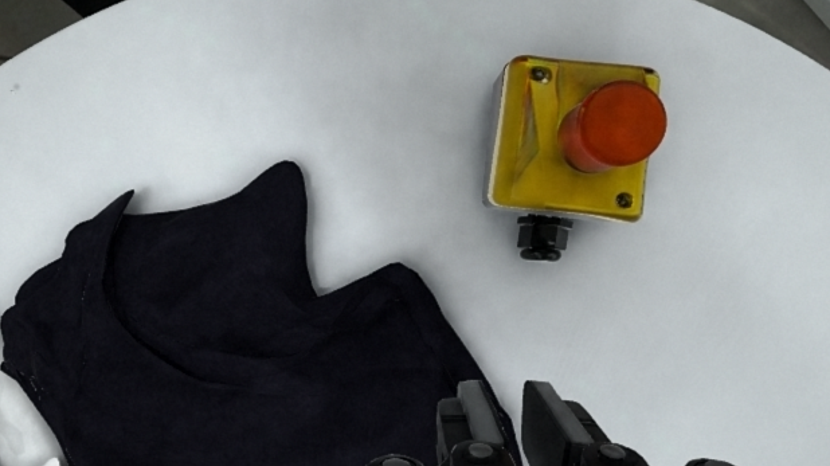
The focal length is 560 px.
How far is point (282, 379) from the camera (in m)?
0.307
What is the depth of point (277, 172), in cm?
31.7
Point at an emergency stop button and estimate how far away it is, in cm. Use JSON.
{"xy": [541, 136], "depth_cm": 27.5}
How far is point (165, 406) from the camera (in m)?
0.308
